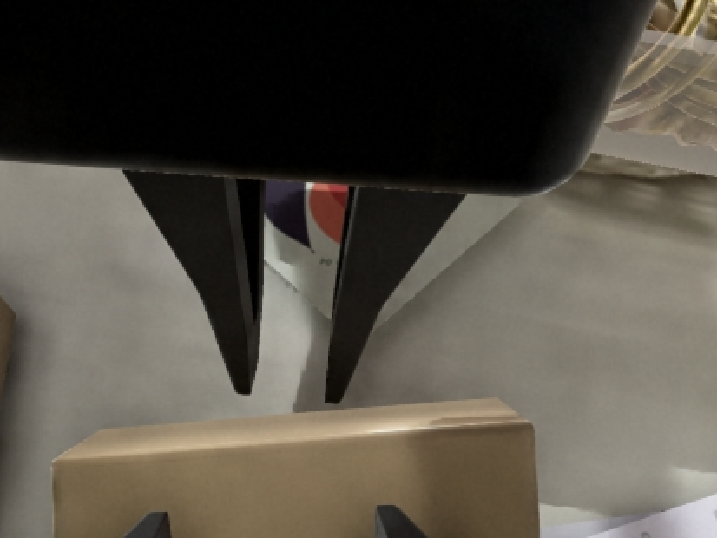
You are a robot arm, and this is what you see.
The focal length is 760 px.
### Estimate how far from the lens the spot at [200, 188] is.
11.8cm

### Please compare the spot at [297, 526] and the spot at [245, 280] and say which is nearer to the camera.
the spot at [297, 526]

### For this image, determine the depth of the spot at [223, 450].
11.7cm

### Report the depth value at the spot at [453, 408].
13.3cm

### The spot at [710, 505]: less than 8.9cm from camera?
no

